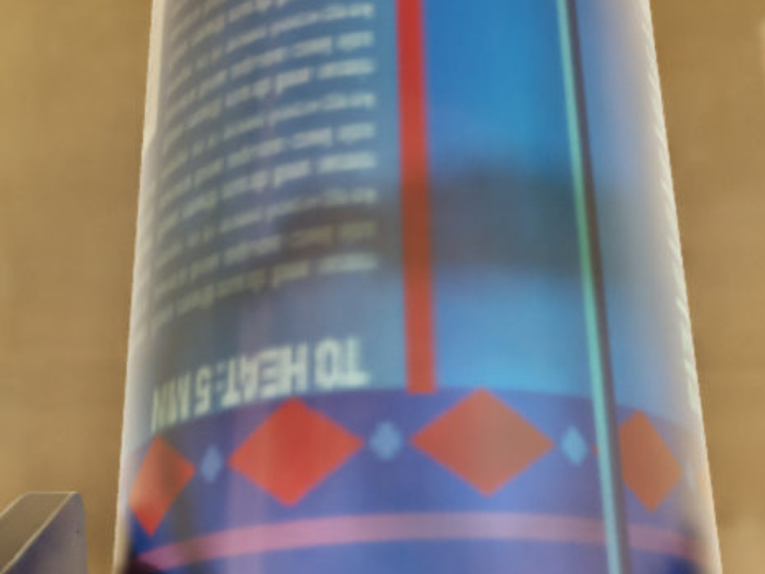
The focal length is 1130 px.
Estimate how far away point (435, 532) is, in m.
0.106
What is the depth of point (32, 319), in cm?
19.3
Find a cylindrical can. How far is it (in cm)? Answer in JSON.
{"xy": [449, 449], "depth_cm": 10.9}
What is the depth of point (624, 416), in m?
0.117
